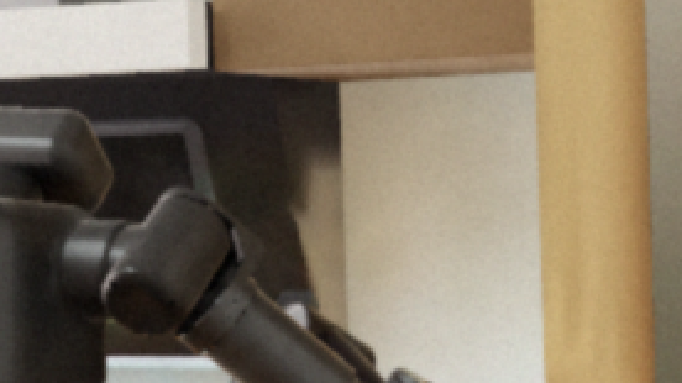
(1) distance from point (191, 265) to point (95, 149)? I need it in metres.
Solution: Roughly 0.25 m in a straight line.
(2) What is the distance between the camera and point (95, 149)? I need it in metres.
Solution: 1.94 m or so.
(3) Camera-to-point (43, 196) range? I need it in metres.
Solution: It's 1.94 m away.
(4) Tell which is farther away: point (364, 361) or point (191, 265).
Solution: Point (364, 361) is further away.
